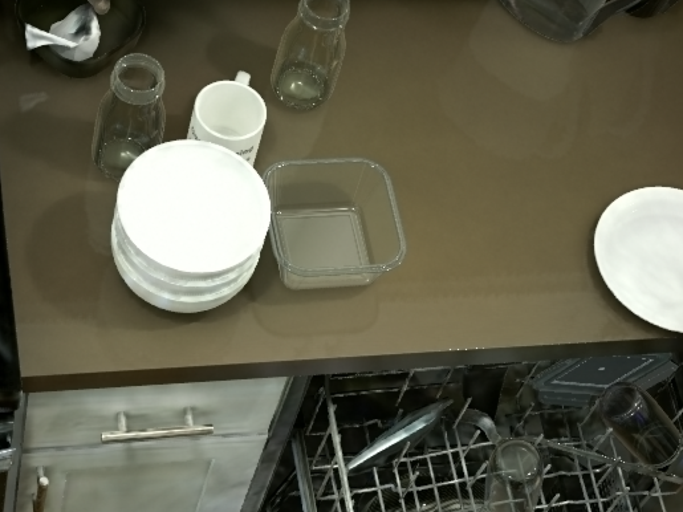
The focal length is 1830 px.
- Depth estimate for the glass bottle at pixel (129, 122), please.
- approximately 199 cm
- Compute the depth of the clear container at pixel (358, 235) in camera coordinates.
- approximately 210 cm
- Could you check which is nearer to the camera, the point at (379, 20) or the point at (158, 228)?
- the point at (158, 228)
- The point at (364, 398) is less than 700 cm from camera, true?
- yes
- Now find how far the glass bottle at pixel (129, 122) is from the clear container at pixel (358, 235).
- approximately 30 cm
- What's the depth to the point at (616, 142)?
- approximately 226 cm
- Could you estimate how far the point at (601, 118) is from the camera?
- approximately 227 cm
- I'd like to know the distance between the point at (601, 118) and the point at (364, 398).
- approximately 74 cm
